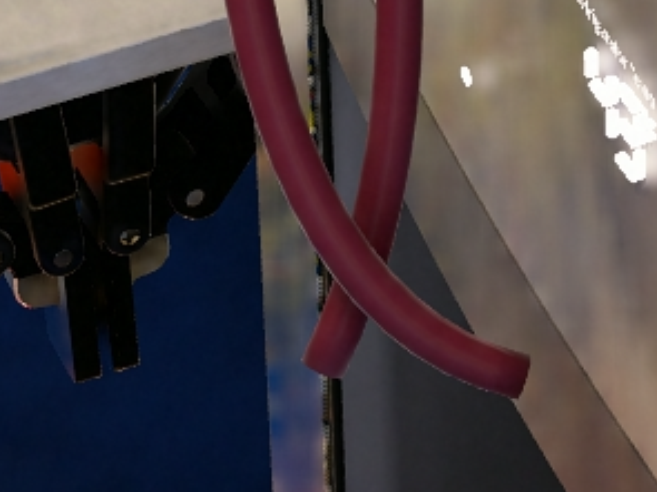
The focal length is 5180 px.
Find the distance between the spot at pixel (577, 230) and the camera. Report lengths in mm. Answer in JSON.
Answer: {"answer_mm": 825}
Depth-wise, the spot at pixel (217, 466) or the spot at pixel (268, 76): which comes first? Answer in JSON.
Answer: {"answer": "spot at pixel (268, 76)"}
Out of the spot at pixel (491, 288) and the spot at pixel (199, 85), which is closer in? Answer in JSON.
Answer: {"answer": "spot at pixel (491, 288)"}
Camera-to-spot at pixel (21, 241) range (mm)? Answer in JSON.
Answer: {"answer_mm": 1273}
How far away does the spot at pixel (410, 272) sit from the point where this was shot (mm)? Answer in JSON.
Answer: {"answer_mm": 1016}
